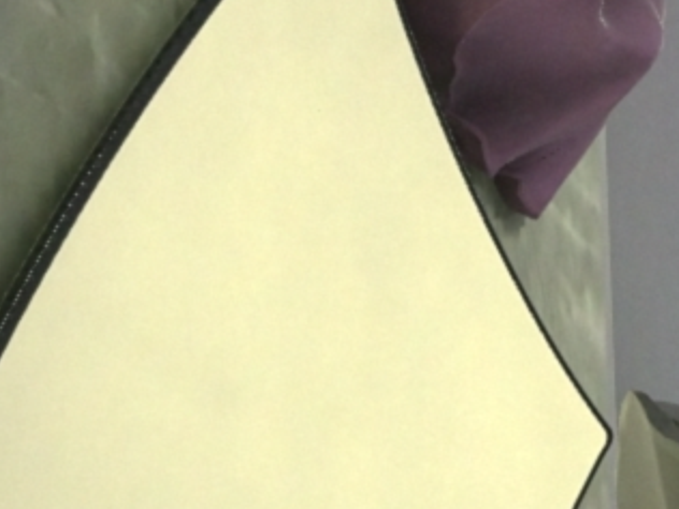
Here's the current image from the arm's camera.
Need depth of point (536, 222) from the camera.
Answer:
About 512 millimetres from the camera.
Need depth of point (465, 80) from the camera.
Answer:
About 428 millimetres from the camera.
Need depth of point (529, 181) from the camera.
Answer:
About 475 millimetres from the camera.
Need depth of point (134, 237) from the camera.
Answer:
About 300 millimetres from the camera.
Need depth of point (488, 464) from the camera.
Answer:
About 435 millimetres from the camera.
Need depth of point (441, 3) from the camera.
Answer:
About 408 millimetres from the camera.
